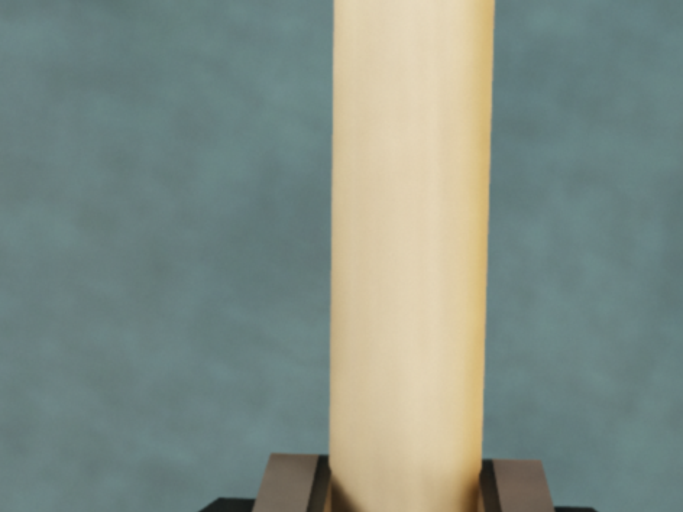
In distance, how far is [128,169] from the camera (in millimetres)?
284

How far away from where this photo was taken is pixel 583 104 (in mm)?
278

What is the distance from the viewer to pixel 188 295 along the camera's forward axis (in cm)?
28.9

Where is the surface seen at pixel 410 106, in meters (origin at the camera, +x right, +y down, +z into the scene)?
(0.006, -0.014, 0.134)

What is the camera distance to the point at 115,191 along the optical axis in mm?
285

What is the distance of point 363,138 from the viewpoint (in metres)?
0.14

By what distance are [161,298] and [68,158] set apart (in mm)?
33

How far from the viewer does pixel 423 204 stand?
0.448 ft

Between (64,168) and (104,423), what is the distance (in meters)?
0.05

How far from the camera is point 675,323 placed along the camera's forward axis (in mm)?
288

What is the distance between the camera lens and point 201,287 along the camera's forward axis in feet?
0.95

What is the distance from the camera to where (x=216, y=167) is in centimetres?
28.3

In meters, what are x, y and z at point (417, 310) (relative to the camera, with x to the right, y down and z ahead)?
(0.007, 0.005, 0.139)

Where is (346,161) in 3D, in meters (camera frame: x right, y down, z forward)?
(0.000, -0.009, 0.139)

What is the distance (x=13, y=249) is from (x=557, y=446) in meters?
0.11
